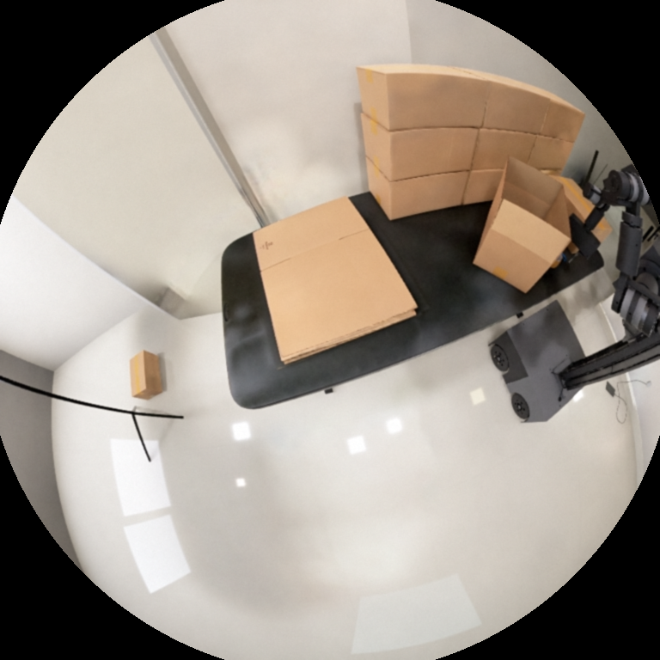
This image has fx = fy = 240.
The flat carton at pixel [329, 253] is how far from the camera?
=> 82.2 centimeters
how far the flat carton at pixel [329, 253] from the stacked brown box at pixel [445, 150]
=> 57.6 centimeters
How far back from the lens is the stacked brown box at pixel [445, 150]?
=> 59.3 centimeters
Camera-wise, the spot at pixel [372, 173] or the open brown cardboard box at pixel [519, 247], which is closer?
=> the open brown cardboard box at pixel [519, 247]
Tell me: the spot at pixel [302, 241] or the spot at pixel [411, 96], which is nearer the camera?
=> the spot at pixel [411, 96]
